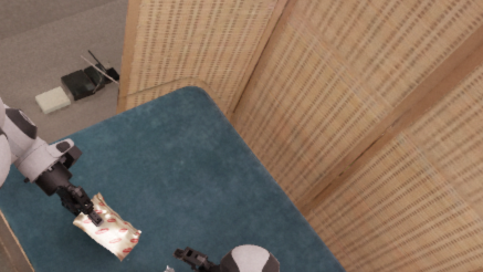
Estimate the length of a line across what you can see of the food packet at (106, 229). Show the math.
Real span ≈ 8.4 cm
Edge pixels: (97, 241), (119, 215)
Span in pixels = √((119 - 97)² + (241 - 215)²) = 34 px
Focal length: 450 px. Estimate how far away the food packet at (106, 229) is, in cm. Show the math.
Depth = focal length × real span / span in pixels = 450 × 8.4 / 34 = 111.2 cm
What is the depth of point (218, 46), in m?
1.477
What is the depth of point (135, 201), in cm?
121.4
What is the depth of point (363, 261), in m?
1.653
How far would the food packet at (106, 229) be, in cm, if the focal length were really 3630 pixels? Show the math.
Depth = focal length × real span / span in pixels = 3630 × 8.4 / 34 = 896.8 cm
